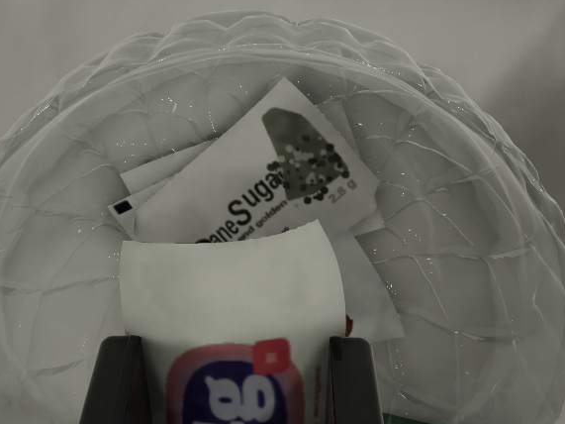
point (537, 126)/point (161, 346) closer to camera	point (161, 346)
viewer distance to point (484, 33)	19.9 centimetres
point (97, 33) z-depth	19.8 centimetres
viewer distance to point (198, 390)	13.6 centimetres
